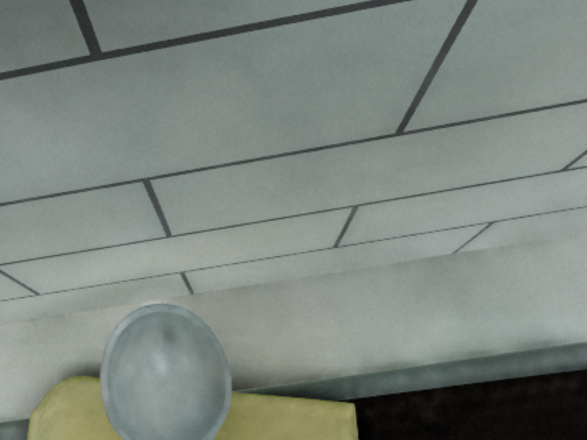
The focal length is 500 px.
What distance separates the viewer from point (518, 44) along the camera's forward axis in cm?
8.5

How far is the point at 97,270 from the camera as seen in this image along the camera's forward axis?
0.14 meters

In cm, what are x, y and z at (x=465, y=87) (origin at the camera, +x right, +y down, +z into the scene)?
(2.7, -2.3, 9.4)

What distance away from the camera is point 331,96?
0.09 meters

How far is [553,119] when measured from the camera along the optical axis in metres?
0.12

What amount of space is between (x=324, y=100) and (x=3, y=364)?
168 millimetres

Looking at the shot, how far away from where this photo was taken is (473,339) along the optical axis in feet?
0.68

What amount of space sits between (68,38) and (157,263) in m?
0.10

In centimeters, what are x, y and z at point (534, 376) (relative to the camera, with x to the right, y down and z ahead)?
(7.1, 4.8, 20.0)

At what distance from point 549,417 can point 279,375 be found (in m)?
0.08

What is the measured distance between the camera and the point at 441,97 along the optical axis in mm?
95

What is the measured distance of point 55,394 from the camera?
6.70 inches

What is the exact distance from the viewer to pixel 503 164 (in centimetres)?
13.4

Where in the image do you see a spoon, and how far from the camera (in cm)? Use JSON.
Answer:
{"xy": [172, 388], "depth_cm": 15.4}
